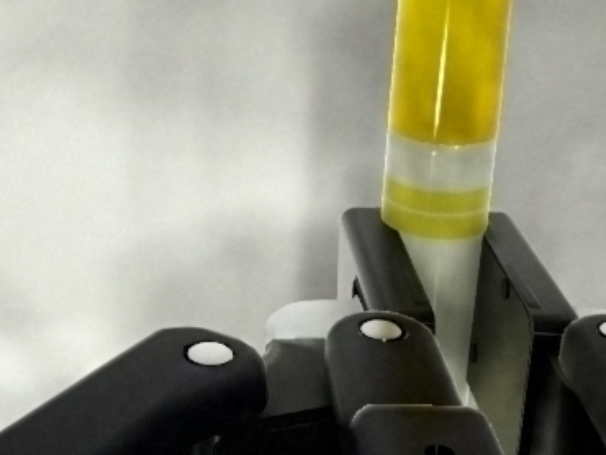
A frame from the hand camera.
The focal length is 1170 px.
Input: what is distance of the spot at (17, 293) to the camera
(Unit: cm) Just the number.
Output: 22.3
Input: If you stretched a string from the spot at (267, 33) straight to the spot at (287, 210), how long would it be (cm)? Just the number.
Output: 3.4
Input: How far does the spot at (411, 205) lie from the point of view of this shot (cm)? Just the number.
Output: 15.6
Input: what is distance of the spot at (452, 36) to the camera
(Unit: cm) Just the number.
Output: 14.6
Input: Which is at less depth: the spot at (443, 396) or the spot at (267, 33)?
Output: spot at (443, 396)
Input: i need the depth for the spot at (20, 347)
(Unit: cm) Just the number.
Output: 22.7
